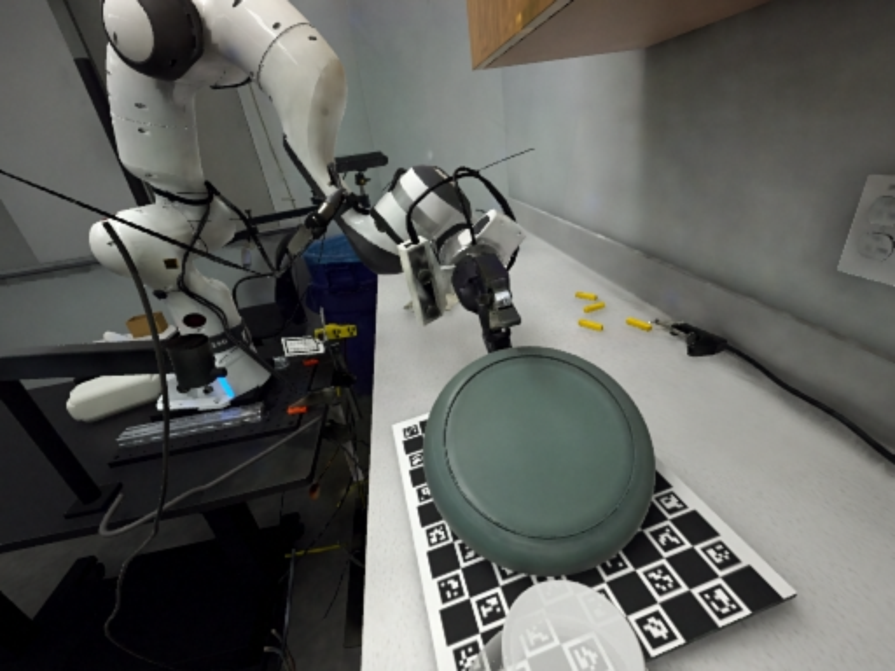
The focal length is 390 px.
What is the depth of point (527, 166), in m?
1.548
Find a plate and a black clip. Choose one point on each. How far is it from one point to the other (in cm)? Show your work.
Plate: at (555, 474), depth ≈ 38.5 cm
Black clip: at (693, 336), depth ≈ 70.0 cm
Offset in the image plane ≈ 35.8 cm
Depth offset = 70.0 - 38.5 = 31.5 cm
Total distance = √(offset in the image plane² + depth offset²) = √(35.8² + 31.5²) = 47.7 cm
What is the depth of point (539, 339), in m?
0.805
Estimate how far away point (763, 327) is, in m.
0.606
